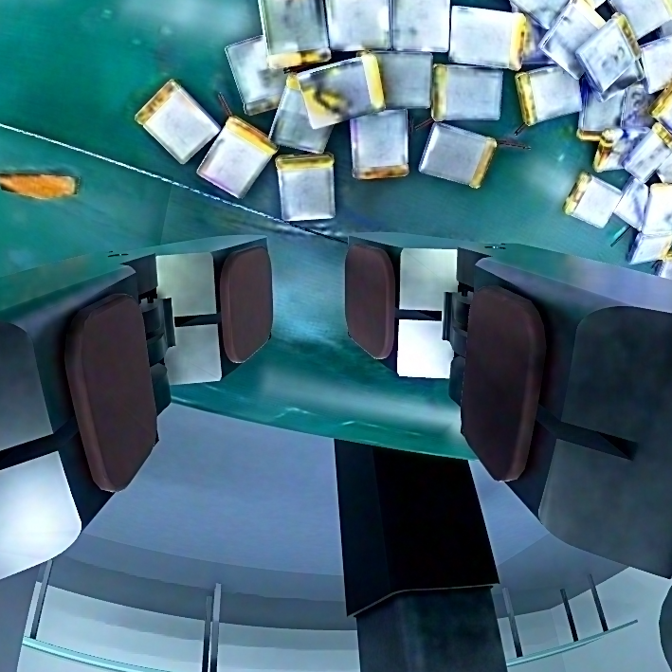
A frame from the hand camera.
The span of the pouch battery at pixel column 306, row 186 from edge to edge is 0.019 metres.
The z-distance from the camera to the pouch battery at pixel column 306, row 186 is 0.155 metres.
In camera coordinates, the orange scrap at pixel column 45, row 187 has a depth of 0.150 metres.
